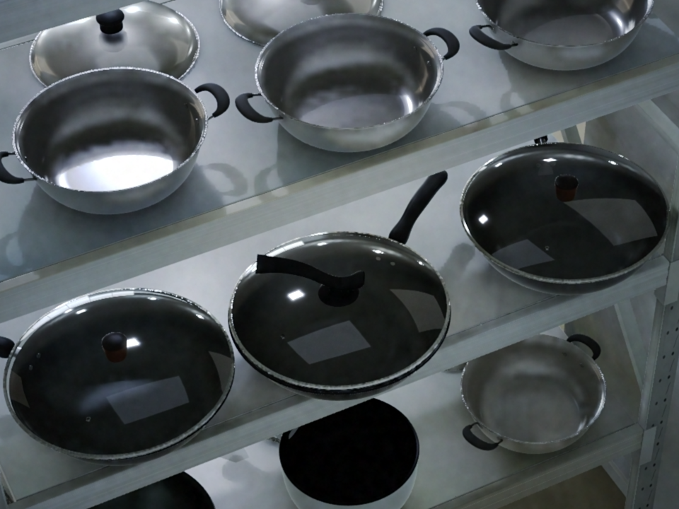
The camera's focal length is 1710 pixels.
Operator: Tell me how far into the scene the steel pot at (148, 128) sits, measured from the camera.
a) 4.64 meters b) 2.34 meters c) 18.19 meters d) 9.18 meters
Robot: b
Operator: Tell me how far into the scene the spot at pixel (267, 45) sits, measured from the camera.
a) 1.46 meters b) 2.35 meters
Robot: b
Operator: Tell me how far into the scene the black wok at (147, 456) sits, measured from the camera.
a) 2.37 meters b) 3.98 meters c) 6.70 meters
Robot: a
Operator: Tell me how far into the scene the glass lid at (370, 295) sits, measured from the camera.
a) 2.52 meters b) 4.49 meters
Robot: a
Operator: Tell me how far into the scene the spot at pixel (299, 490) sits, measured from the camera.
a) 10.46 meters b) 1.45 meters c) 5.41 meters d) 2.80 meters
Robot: d
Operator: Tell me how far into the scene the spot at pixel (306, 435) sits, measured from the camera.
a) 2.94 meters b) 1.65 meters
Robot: a
